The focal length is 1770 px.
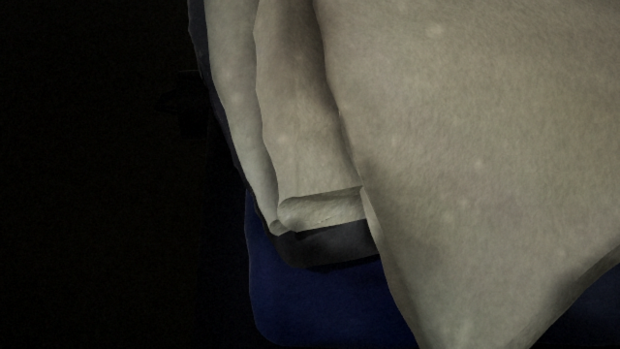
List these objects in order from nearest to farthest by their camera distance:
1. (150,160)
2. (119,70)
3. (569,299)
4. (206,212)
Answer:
(569,299) → (206,212) → (150,160) → (119,70)

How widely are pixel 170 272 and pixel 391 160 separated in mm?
787

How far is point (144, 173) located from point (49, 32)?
0.242 metres

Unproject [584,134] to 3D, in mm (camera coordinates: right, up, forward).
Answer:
(98, 14, 629)

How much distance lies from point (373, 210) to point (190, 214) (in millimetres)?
823

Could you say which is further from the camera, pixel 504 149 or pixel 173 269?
pixel 173 269

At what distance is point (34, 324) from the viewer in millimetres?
1357

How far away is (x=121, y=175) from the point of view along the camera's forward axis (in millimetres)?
1487

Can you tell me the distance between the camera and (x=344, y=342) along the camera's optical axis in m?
0.706

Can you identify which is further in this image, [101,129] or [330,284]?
[101,129]

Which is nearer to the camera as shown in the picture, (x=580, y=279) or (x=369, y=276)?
(x=580, y=279)

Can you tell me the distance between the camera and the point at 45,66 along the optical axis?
1619 mm

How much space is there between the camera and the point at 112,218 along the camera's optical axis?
144.5 centimetres

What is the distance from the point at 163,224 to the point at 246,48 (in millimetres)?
777

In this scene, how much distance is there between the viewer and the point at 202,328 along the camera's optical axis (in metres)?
0.739

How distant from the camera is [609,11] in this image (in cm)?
65.5

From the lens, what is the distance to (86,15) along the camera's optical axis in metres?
1.677

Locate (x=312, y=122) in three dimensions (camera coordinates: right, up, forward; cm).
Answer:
(0.1, 1.8, 62.5)

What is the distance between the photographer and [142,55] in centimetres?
161.9

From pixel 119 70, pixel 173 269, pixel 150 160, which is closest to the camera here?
pixel 173 269

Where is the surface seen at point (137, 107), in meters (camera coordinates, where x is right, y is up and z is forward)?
(-0.153, 0.059, 1.559)

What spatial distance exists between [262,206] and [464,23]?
10.0 centimetres

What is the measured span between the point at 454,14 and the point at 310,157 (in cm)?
7.6
